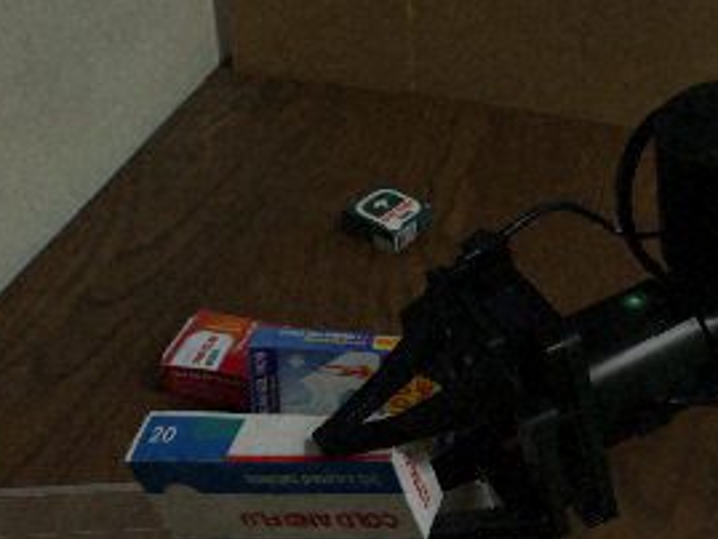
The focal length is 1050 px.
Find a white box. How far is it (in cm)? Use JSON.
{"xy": [273, 473], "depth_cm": 41.3}
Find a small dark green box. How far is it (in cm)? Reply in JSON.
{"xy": [399, 220], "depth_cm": 96.6}
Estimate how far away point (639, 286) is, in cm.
43.8
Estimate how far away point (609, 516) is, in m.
0.440
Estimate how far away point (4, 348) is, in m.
0.839
